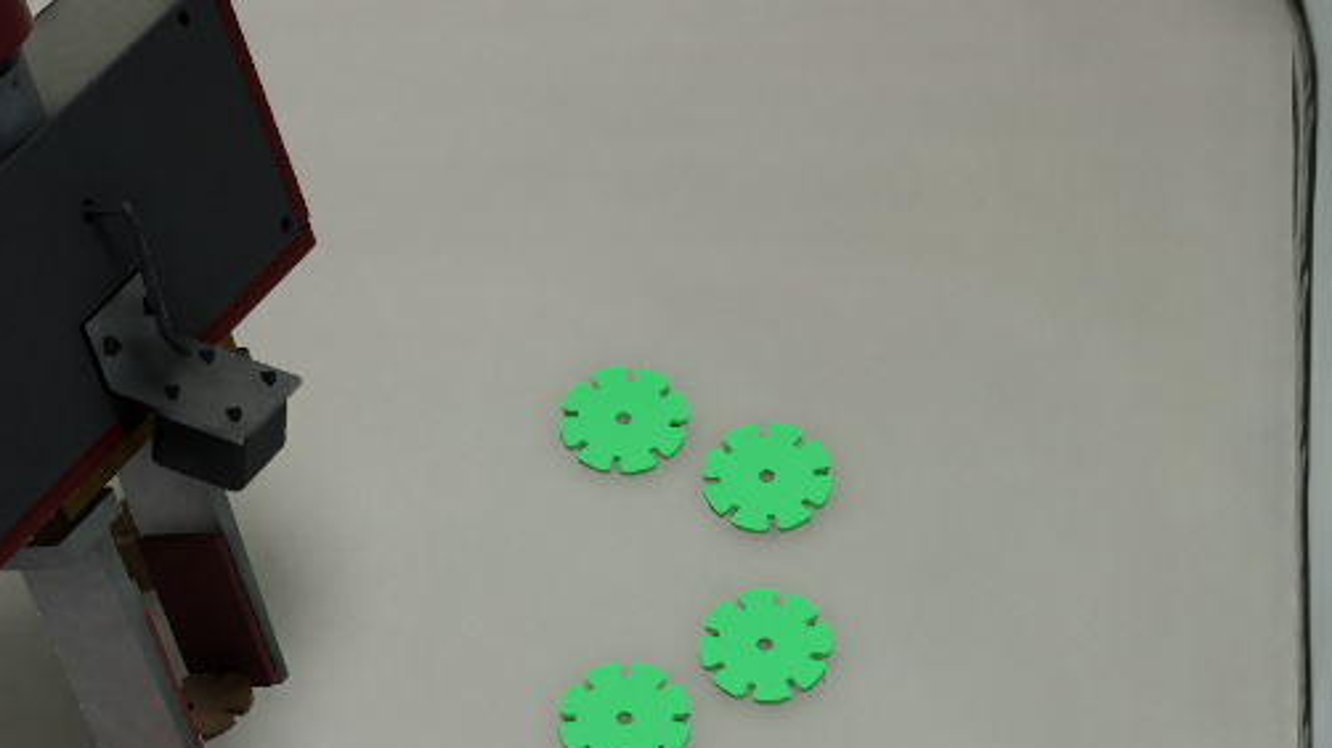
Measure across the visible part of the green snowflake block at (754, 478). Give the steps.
True size ≈ 3.2 cm
Endpoints: (703, 478), (830, 478)
Size in pixels = 830 - 703 = 127 px
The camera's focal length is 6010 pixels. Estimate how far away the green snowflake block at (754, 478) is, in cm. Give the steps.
Distance = focal length · true size / size in pixels = 6010 · 3.2 / 127 = 151.4 cm
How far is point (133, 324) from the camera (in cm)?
136.2
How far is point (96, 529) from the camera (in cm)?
135.6
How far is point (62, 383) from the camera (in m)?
1.342
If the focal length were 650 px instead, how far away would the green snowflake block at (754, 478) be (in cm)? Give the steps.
Distance = focal length · true size / size in pixels = 650 · 3.2 / 127 = 16.4 cm
